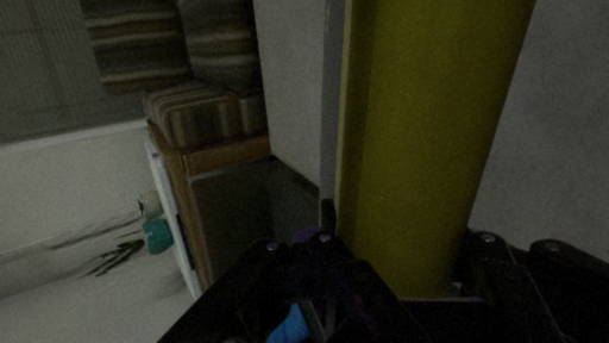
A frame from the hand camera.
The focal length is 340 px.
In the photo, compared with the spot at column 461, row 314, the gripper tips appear higher.
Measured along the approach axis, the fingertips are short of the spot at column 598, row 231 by 0.068 metres.
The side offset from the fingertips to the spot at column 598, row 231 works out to 0.174 metres to the right.
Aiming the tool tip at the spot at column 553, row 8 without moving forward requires 0.132 metres to the right and 0.105 metres up.
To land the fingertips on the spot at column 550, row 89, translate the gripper 0.141 metres to the right, 0.052 metres up and 0.103 metres forward.
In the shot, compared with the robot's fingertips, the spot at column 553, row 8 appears higher.
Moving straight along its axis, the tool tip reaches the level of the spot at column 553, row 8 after 0.105 metres.
